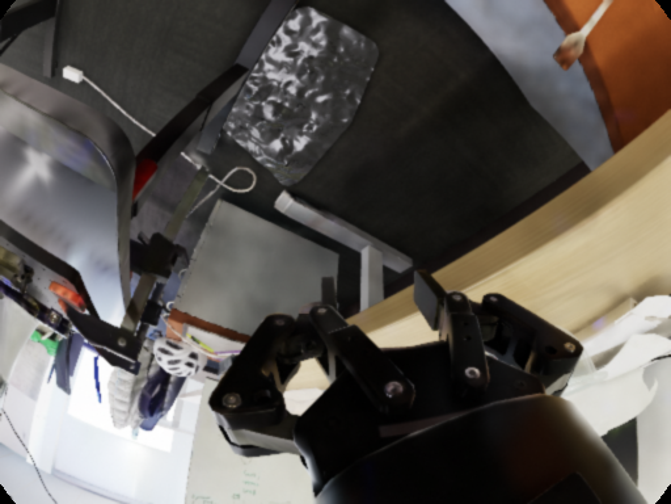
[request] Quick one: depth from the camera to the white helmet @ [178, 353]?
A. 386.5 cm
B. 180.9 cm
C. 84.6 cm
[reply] C
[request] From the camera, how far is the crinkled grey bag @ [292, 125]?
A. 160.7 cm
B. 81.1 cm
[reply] B
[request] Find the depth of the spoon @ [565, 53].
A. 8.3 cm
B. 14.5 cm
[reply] B
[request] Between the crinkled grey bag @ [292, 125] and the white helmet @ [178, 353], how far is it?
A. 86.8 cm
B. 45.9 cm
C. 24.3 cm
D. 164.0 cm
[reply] A
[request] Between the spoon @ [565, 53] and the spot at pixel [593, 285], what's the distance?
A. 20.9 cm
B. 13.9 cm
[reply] A
